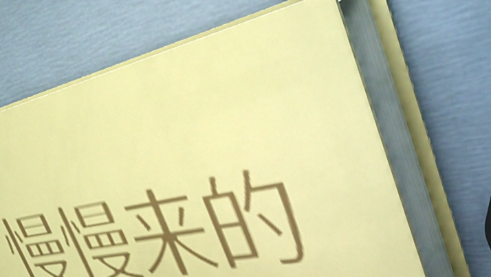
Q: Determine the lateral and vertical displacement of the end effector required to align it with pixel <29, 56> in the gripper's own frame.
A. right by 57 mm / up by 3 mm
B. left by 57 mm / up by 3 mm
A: B
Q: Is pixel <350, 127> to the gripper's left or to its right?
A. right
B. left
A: A
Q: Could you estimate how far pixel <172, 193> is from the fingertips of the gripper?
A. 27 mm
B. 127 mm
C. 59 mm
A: A
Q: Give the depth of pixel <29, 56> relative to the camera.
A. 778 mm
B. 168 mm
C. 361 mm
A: B
